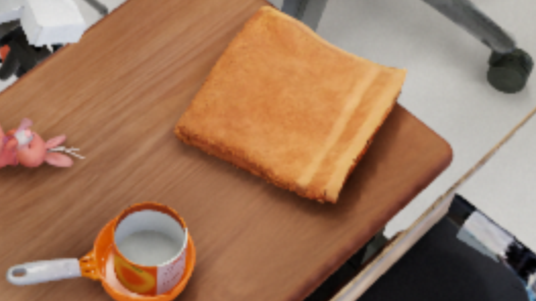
Query: Not the length, the width: how wide is the orange folded towel? Give it in cm. A rough figure will do.
Result: Approximately 17 cm.
Query: How far is the orange folded towel from me, looking through this camera? Give it in cm. A rough figure will do.
Result: About 127 cm from the camera.
Query: What is the depth value of the orange toy pan at <41, 269>? Give it in cm. A rough figure will do.
Result: 114 cm.
